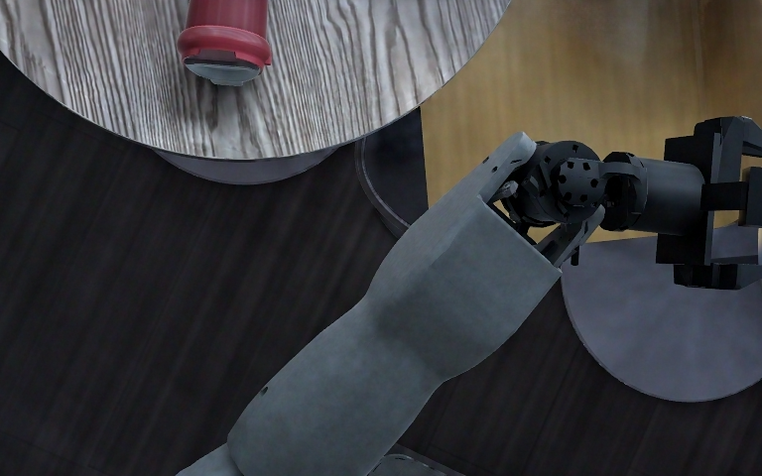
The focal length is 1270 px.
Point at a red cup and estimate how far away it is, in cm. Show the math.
Pixel: (212, 45)
Edge pixels: (176, 43), (268, 43)
Apparent size = 268 - 176 = 92 px
Actual size ≈ 8.3 cm
Depth = focal length × actual size / apparent size = 1270 × 8.3 / 92 = 114.6 cm
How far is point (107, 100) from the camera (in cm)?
120.3
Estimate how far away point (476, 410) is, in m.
2.30
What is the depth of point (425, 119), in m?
1.56
